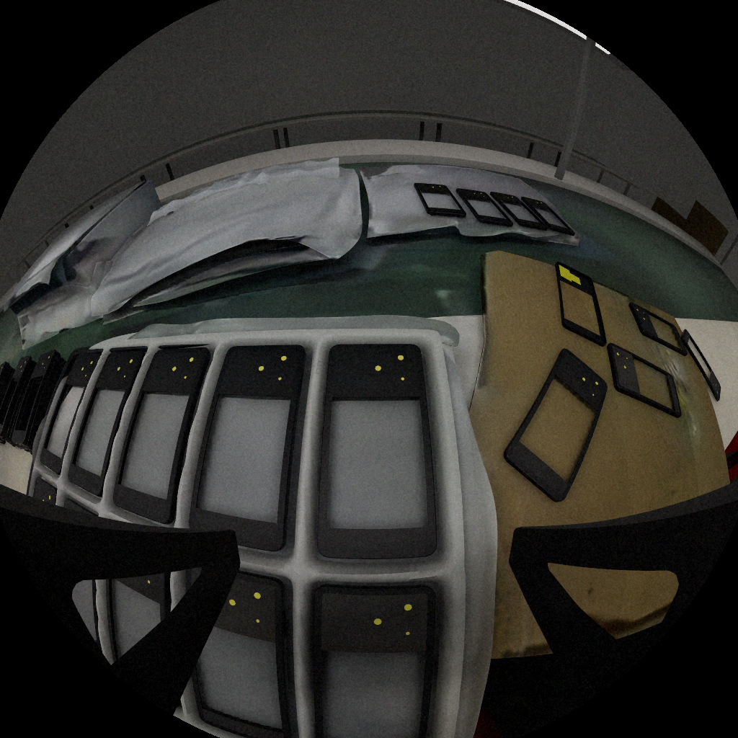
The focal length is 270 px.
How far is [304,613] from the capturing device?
0.382 feet

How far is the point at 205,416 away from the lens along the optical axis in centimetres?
19.1

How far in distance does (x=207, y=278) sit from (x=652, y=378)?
2.184 ft

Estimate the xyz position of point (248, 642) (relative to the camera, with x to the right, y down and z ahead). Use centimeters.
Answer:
(-8.2, 18.6, 10.6)

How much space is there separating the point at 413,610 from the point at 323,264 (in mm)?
424

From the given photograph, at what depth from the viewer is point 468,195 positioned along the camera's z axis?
0.48 metres

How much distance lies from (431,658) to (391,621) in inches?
1.61

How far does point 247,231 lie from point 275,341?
0.22 m

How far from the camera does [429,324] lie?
0.23 meters

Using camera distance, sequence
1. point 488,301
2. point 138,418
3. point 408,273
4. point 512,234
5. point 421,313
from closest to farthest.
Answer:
point 138,418 → point 488,301 → point 421,313 → point 408,273 → point 512,234

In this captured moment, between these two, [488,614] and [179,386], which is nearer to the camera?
[488,614]

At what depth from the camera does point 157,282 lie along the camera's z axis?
1.152 ft

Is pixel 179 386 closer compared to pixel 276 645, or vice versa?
pixel 276 645

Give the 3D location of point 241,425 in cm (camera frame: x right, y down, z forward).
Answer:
(-10.0, 4.4, 19.6)

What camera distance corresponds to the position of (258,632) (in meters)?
0.11

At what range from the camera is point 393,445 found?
188 millimetres

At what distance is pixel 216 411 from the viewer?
20.1cm

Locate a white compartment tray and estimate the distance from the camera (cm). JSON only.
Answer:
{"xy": [452, 542], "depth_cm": 14.0}
